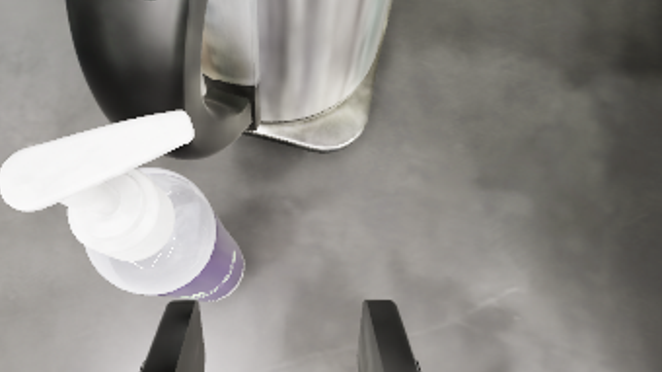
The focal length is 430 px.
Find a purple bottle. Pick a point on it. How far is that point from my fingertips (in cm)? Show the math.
Where the fingertips would meet: at (282, 329), depth ≈ 10.2 cm
Purple bottle: at (201, 261), depth ≈ 15.8 cm
Forward = object depth - fingertip depth = 15.8 - 10.2 = 5.6 cm
Right of the fingertips ≈ -3.0 cm
Down from the fingertips ≈ -0.8 cm
Distance = sqrt(forward^2 + right^2 + down^2) = sqrt(5.6^2 + (-3.0)^2 + (-0.8)^2) = 6.4 cm
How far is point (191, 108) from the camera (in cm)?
15.7
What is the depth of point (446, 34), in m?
0.340
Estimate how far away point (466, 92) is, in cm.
32.9
